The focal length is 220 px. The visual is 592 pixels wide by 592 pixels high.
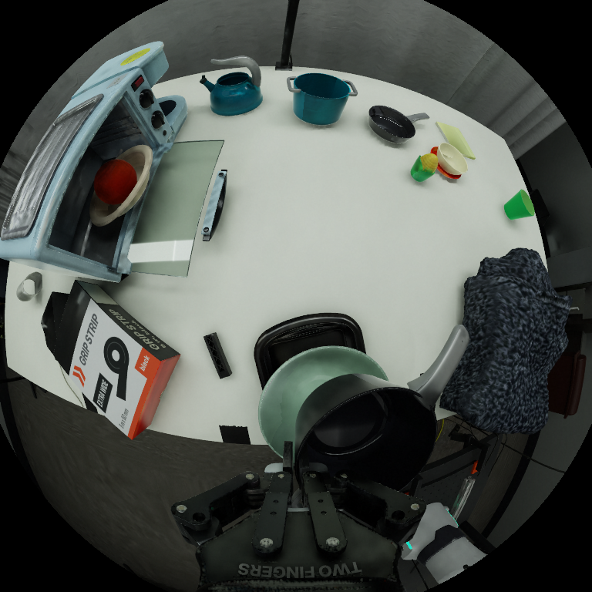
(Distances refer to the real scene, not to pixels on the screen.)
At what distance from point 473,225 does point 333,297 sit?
0.386 meters

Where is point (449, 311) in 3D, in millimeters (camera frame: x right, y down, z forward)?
(288, 30, 346)

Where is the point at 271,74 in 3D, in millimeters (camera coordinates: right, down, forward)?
(-65, -596, 382)

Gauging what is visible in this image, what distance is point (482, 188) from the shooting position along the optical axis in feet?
1.286

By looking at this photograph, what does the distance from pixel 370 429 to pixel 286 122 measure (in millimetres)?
538

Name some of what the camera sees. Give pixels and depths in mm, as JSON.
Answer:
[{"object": "black saucepan", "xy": [351, 413], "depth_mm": 205}, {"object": "green cup", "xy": [514, 209], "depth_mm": 352}, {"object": "teal pot", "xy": [319, 107], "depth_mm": 308}, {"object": "teal kettle", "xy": [227, 99], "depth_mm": 313}, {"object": "dark blue knitted cloth", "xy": [520, 340], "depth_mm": 209}]

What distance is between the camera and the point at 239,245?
1.081 ft

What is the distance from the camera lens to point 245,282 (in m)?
0.325

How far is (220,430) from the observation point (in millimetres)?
298

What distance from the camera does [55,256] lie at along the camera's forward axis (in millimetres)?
142

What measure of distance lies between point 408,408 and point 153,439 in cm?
145.4

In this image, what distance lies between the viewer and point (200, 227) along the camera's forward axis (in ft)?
1.076

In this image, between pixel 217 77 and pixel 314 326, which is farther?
pixel 217 77

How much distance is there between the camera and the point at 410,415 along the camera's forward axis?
0.560 ft

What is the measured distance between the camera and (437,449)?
1062mm

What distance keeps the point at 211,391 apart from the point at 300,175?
386 mm

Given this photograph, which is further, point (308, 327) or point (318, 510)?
point (308, 327)
